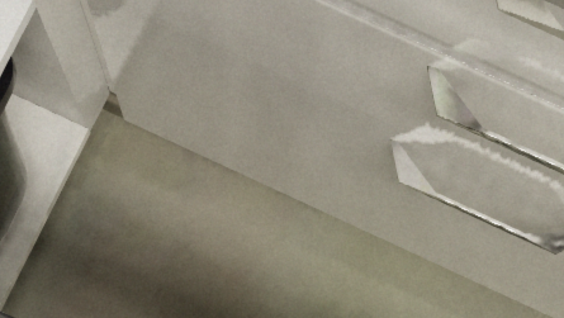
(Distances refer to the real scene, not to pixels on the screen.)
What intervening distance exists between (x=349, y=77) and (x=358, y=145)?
0.518ft

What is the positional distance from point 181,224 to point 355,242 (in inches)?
7.07

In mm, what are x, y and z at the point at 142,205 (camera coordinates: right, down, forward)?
(-143, 48, 1438)

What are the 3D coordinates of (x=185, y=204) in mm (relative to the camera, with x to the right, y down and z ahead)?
(-99, 47, 1440)

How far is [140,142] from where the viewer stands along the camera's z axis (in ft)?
4.77

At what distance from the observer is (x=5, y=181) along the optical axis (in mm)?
1216

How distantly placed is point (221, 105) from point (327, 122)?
5.07 inches

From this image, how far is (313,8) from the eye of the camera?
0.80 m

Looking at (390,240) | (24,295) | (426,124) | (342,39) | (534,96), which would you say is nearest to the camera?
(534,96)

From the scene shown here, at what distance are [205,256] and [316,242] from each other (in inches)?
4.49

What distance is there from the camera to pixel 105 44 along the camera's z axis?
109.9cm

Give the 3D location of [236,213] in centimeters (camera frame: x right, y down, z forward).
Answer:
(-4.7, 5.6, 144.0)

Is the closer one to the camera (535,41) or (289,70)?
(535,41)

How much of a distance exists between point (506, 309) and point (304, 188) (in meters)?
0.29

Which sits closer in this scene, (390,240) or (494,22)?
(494,22)

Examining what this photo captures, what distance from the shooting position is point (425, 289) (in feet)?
4.69

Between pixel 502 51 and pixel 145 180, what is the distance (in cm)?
76.1

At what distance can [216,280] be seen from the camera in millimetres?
1424

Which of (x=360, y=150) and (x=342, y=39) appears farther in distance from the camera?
(x=360, y=150)

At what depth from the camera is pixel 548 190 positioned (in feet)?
3.04

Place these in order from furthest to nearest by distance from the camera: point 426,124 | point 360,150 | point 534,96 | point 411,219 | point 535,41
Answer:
point 411,219 → point 360,150 → point 426,124 → point 534,96 → point 535,41

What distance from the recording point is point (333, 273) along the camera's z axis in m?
1.43

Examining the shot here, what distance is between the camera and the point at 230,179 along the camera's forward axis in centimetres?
144.8
